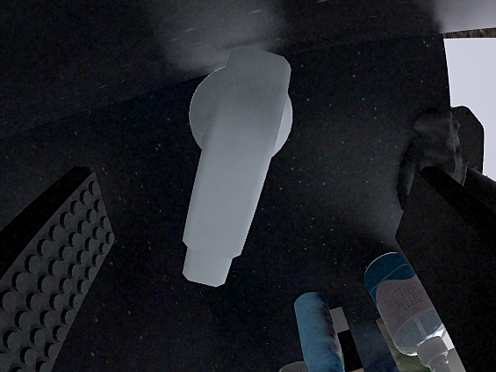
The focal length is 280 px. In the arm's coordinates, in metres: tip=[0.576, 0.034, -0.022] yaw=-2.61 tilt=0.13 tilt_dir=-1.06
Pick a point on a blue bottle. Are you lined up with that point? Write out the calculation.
Blue bottle: pixel (322, 329)
Going straight down, the gripper lands at: (256, 169)
Error right in the image ≈ 0.083 m
Error up in the image ≈ -0.238 m
Image right, in the arm's axes = (cos(yaw), sin(yaw)) = (cos(-2.61), sin(-2.61)) = (-0.862, -0.507)
Image up, in the arm's axes = (-sin(yaw), cos(yaw)) = (0.507, -0.862)
Move = error right × image right + error up × image up = 0.083 × (-0.862, -0.507) + (-0.238) × (0.507, -0.862) = (-0.192, 0.163) m
New position = tip + move = (0.576, 0.034) + (-0.192, 0.163) = (0.384, 0.197) m
Distance to move = √((-0.192)² + 0.163²) = 0.252 m
Lined up (within 0.02 m)? 0.252 ≥ 0.02, so no
